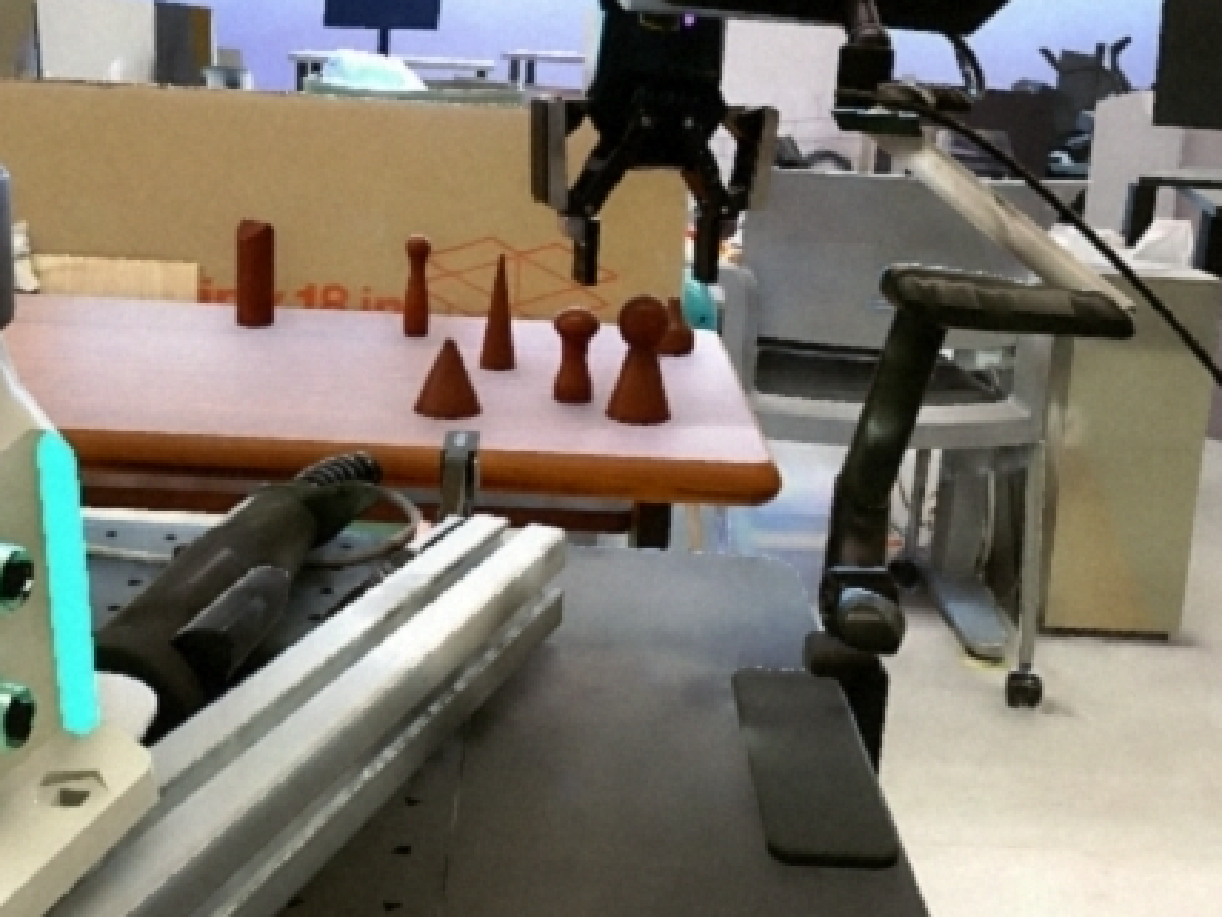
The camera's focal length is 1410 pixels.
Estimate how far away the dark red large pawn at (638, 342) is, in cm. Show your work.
True size ≈ 7.5 cm
Edge pixels: (638, 294), (638, 425)
Size in pixels = 425 - 294 = 131 px
Distance from the camera = focal length · true size / size in pixels = 1410 · 7.5 / 131 = 80.7 cm
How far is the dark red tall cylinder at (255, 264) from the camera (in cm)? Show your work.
True size ≈ 7.6 cm
Edge pixels: (255, 220), (255, 328)
Size in pixels = 328 - 220 = 108 px
Distance from the camera = focal length · true size / size in pixels = 1410 · 7.6 / 108 = 99.2 cm
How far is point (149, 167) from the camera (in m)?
1.10
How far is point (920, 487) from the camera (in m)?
2.54
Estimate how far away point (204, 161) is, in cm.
109.7
